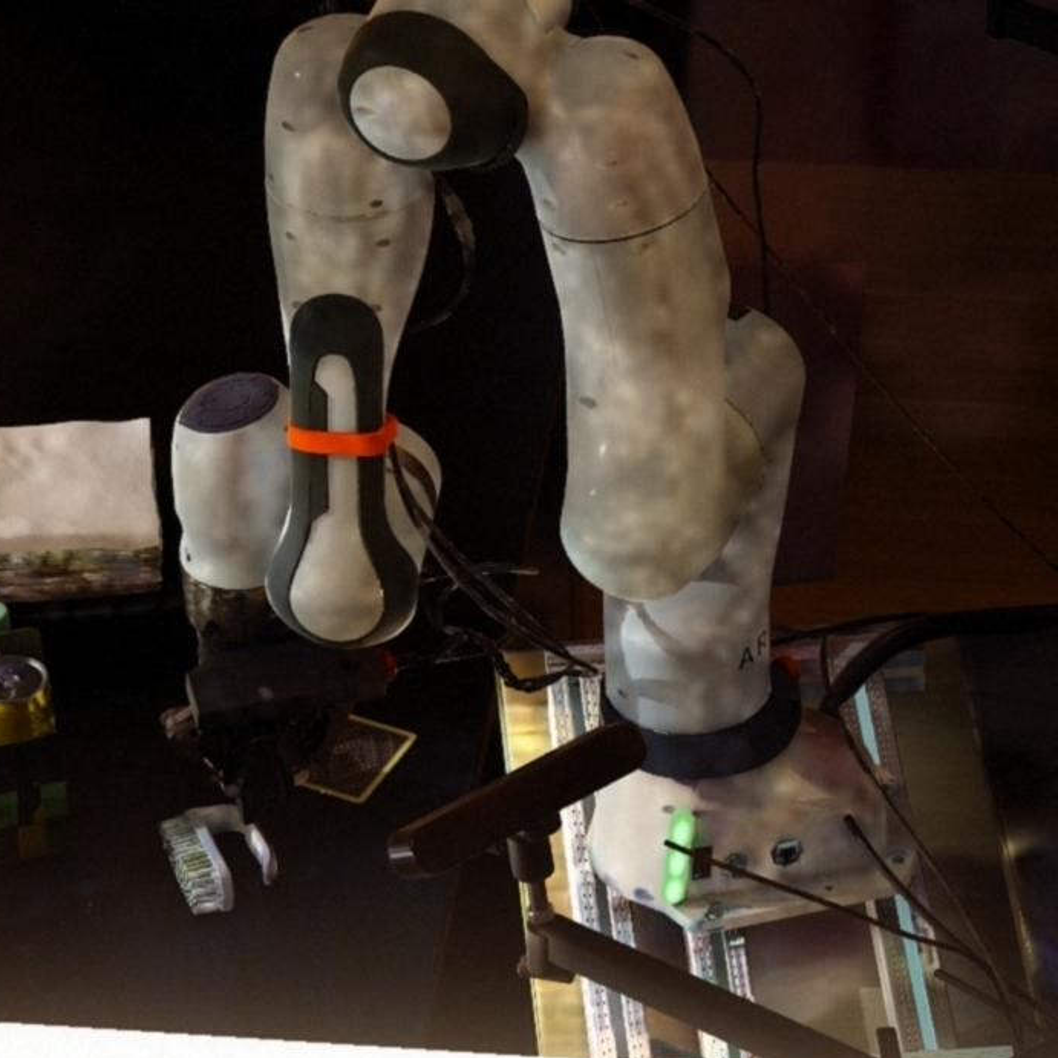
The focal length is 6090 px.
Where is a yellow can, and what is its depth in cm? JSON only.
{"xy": [17, 715], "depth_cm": 427.5}
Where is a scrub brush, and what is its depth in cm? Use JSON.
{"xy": [205, 862], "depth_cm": 429.0}
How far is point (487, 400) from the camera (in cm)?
478.4
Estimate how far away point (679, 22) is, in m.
3.881
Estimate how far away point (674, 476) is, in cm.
387.5
